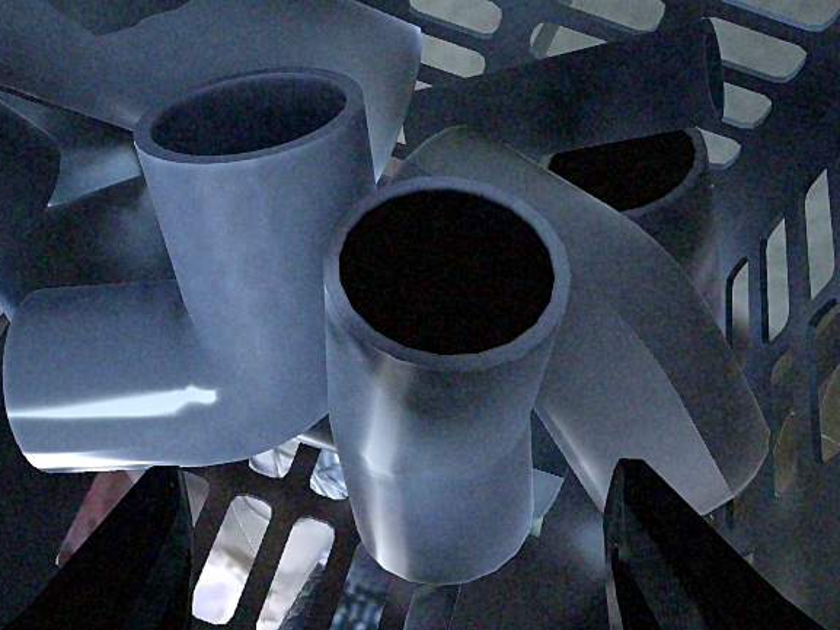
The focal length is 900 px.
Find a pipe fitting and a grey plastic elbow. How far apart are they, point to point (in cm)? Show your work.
Pipe fitting: at (434, 477), depth ≈ 18.1 cm
Grey plastic elbow: at (251, 258), depth ≈ 17.6 cm
Difference in the image plane ≈ 5.6 cm
Depth difference = 18.1 - 17.6 = 0.5 cm
Total distance = √(difference in the image plane² + depth difference²) = √(5.6² + 0.5²) = 5.6 cm
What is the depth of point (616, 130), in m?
0.217
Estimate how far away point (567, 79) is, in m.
0.217
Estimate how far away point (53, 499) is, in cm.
25.0
